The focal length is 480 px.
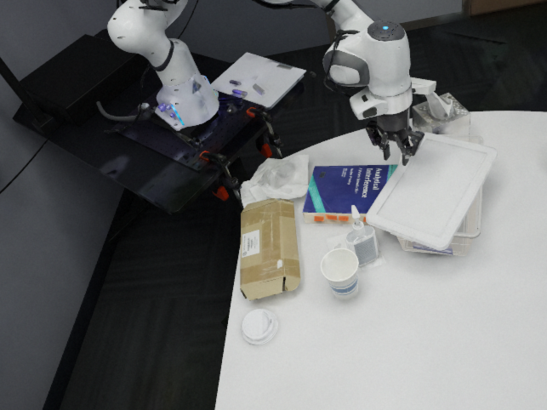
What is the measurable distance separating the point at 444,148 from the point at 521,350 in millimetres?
514

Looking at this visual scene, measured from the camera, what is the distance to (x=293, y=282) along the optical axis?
1169mm

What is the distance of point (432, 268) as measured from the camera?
1150mm

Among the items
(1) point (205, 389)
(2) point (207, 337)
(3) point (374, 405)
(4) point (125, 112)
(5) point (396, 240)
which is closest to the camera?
(3) point (374, 405)

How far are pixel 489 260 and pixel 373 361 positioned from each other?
368 millimetres

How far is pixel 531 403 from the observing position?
914 mm

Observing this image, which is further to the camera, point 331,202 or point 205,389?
point 205,389

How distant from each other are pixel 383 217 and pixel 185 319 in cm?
124.9

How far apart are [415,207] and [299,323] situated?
1.280ft

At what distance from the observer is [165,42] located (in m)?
1.237

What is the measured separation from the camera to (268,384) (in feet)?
3.501

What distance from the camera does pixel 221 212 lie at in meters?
2.461

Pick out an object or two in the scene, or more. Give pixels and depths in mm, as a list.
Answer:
- crumpled white paper [289,172]: 1463 mm
- brown cardboard box [266,226]: 1285 mm
- soap dispenser [362,241]: 1130 mm
- white cup lid [252,325]: 1151 mm
- white box lid [449,182]: 1154 mm
- board [253,84]: 1579 mm

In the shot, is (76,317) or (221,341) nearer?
(221,341)

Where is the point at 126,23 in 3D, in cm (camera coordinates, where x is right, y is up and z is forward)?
(-35.5, 43.8, 114.9)

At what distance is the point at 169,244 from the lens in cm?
240.5

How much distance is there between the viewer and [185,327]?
2068 millimetres

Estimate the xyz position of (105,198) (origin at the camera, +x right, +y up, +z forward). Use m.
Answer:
(-0.855, 0.033, 2.450)
